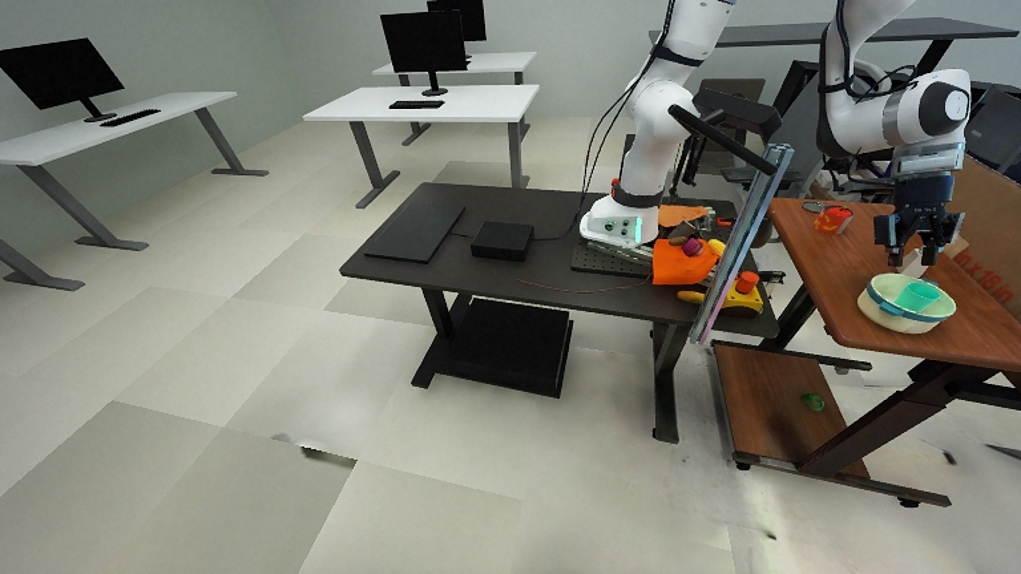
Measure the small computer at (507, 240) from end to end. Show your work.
Real span ≈ 17.9 cm
Endpoints: (473, 238), (531, 243)
Apparent span = sqrt((531 - 473)^2 + (243 - 238)^2) = 58 px
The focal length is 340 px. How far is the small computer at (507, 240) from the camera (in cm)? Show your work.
Depth = focal length * real span / apparent span = 340 * 17.9 / 58 = 104.9 cm
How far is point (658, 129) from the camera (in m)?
0.700
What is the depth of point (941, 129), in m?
0.575
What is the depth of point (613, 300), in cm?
87.5
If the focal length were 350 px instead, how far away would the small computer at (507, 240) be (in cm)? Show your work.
Depth = focal length * real span / apparent span = 350 * 17.9 / 58 = 108.0 cm
